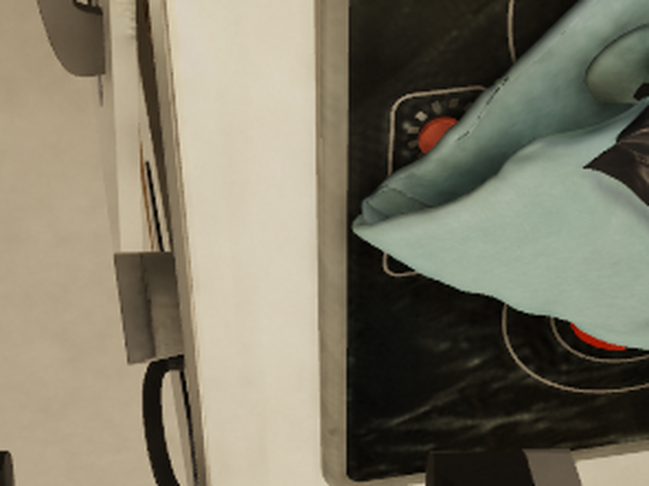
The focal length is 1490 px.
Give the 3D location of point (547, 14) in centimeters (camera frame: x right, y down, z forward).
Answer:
(5.8, -6.0, 40.1)

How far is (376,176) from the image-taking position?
16.79 inches

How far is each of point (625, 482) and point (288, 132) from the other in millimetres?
220

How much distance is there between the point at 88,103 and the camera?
1.23 m

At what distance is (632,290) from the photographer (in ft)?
1.41

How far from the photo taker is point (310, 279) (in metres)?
0.45

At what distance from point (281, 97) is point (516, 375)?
143 mm

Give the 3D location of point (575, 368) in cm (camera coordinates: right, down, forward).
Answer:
(8.3, 4.2, 49.9)

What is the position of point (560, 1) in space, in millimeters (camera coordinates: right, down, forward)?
(61, -63, 399)

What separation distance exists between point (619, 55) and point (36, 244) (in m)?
0.97

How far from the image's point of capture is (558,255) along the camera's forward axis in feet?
1.37

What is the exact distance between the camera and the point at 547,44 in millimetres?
402

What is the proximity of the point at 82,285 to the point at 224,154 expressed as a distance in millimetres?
962

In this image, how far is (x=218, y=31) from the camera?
0.39 m

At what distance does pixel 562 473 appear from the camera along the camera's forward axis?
15.0 centimetres

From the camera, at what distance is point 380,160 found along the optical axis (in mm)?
423

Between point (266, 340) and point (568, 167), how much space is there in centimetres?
12.4
